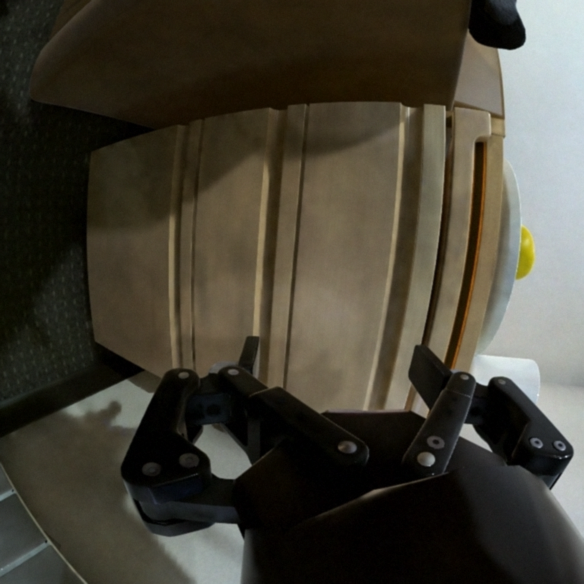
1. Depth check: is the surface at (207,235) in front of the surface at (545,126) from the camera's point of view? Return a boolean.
true
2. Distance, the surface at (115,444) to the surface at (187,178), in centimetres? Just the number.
42.9
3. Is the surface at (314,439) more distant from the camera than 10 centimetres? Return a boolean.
false
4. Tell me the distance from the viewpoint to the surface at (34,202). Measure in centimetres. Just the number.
41.4
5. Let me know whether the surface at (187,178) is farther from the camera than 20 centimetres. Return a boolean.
true
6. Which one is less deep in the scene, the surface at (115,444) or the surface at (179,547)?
surface at (179,547)
